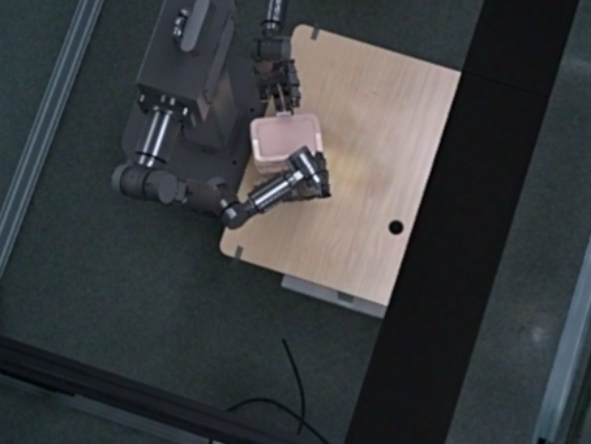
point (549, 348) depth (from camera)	5.1 meters
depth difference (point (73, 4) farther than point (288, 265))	0.8 meters
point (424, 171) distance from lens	4.6 meters
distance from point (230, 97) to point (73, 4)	1.1 meters
